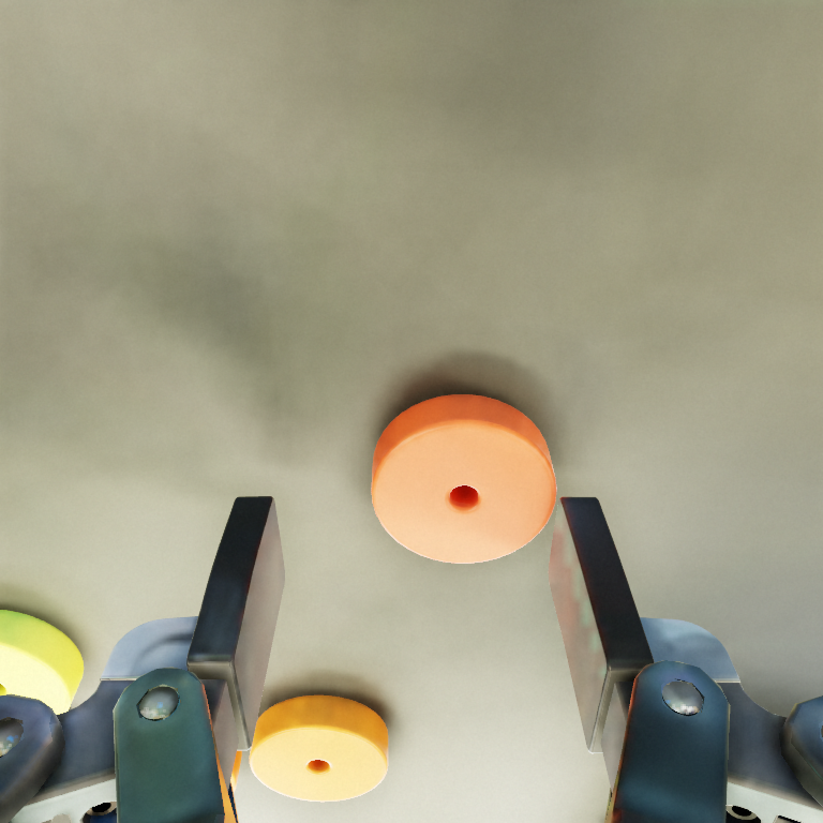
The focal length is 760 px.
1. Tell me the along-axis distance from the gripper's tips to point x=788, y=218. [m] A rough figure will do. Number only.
0.01
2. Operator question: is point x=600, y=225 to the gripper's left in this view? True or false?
false
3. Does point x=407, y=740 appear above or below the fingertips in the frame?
below
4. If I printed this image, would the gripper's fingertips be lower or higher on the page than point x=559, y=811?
higher
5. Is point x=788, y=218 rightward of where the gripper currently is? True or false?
true
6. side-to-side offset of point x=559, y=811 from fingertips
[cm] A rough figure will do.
right by 4
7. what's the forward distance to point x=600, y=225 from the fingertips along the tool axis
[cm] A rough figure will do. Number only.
1
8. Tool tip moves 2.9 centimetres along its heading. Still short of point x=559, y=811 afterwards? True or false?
false
